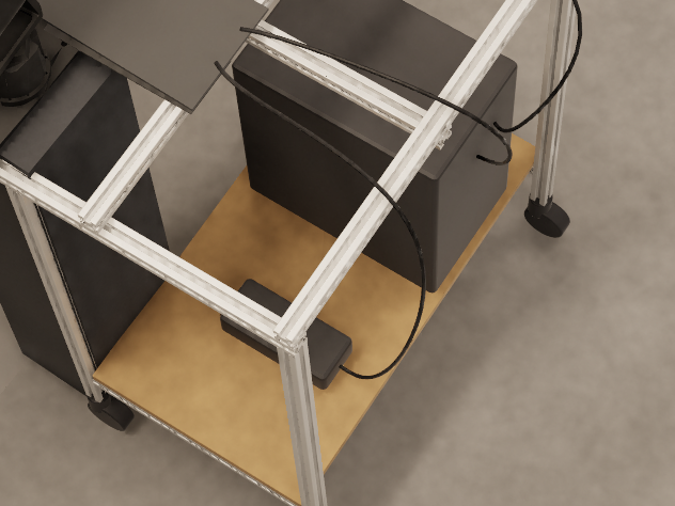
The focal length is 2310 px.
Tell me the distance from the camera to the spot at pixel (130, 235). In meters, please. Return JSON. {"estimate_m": 2.08}
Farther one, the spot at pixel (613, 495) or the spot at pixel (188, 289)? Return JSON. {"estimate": "spot at pixel (613, 495)"}
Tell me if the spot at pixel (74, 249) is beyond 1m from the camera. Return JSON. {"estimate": true}
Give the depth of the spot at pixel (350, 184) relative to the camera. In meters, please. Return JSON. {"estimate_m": 2.44}
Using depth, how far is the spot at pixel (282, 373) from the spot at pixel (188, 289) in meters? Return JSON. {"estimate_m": 0.12}
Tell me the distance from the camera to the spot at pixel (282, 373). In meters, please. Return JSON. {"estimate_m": 2.10}
